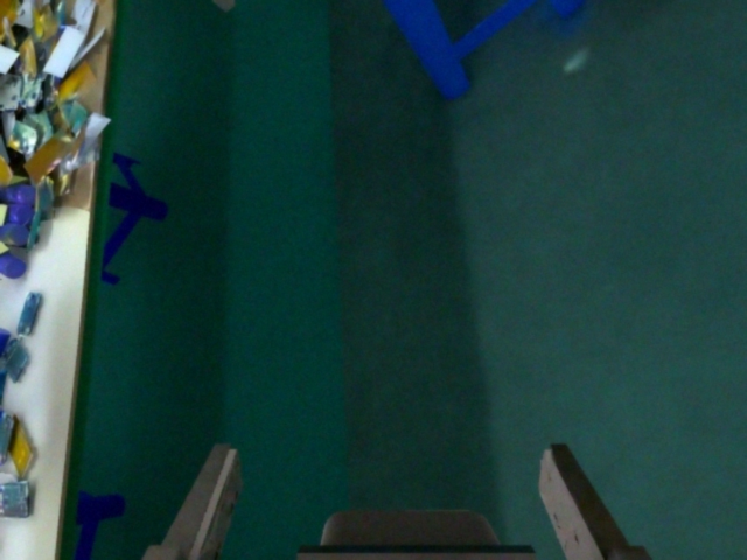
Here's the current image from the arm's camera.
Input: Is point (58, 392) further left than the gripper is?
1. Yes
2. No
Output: 1.
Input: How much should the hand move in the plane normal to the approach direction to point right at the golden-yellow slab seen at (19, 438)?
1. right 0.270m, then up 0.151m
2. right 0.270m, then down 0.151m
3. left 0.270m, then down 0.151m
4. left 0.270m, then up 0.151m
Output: 3.
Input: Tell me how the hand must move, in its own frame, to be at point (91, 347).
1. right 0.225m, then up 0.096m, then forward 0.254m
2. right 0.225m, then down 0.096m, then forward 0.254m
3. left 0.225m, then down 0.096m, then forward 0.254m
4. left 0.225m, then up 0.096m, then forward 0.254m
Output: 3.
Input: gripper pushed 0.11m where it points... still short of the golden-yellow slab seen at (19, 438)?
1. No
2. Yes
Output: 2.
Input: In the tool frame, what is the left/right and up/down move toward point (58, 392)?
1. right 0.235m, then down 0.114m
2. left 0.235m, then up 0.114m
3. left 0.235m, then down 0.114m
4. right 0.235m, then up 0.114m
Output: 3.
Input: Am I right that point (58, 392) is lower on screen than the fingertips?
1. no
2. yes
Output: 1.
